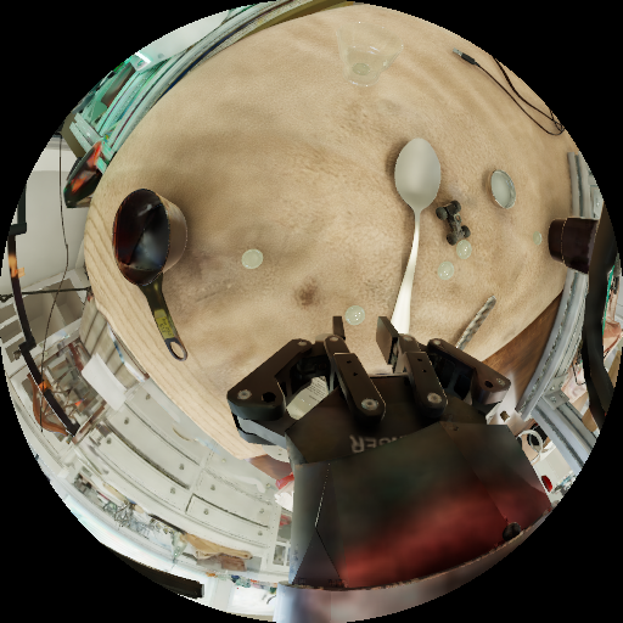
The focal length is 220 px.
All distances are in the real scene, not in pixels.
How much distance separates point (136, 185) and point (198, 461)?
1.575 metres

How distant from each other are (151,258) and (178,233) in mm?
66

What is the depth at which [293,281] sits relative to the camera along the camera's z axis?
7.49 inches

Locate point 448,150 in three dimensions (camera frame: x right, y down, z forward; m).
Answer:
(0.131, -0.154, 0.135)

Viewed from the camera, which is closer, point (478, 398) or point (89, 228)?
point (478, 398)

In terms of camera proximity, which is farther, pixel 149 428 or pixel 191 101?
pixel 149 428

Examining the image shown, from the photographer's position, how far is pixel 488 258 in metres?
0.169

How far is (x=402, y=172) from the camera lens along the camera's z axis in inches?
5.72

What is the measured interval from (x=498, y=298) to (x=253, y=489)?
1.828 m

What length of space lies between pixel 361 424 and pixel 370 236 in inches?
6.00

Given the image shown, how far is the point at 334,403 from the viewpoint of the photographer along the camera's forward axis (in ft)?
0.259

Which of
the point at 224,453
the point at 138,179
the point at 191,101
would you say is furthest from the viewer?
the point at 224,453

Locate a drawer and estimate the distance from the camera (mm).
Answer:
(124, 430), 781 mm

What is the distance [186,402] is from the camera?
0.845ft

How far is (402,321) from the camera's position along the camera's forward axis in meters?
0.194

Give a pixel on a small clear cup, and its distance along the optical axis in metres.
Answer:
(353, 76), 0.105 metres

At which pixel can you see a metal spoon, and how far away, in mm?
(414, 160), 138 mm

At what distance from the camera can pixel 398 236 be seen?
17.1 centimetres

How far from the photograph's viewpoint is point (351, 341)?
0.683ft

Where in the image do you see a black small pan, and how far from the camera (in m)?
(163,226), 0.171 m

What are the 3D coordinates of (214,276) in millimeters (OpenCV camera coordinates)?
(-93, -33, 192)
